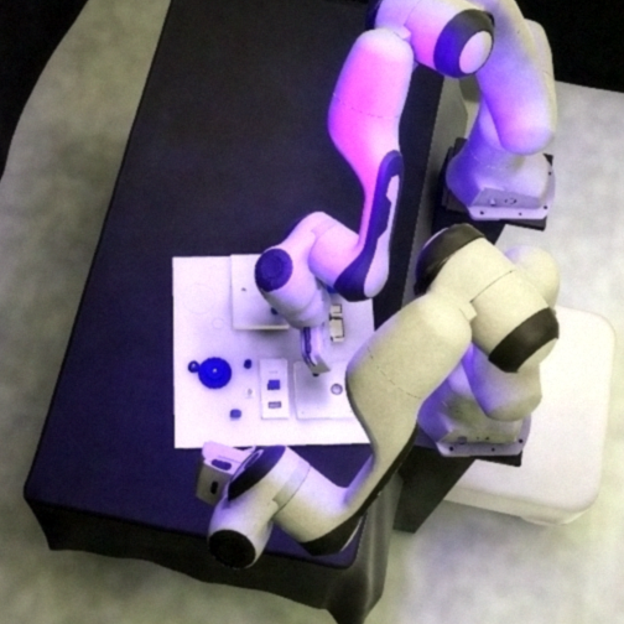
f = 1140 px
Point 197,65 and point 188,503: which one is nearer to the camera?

Point 188,503.

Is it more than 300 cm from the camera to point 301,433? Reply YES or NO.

NO.

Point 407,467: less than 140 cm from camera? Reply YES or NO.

NO.

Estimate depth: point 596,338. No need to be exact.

~281 cm.

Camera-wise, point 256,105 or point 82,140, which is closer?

Point 256,105.

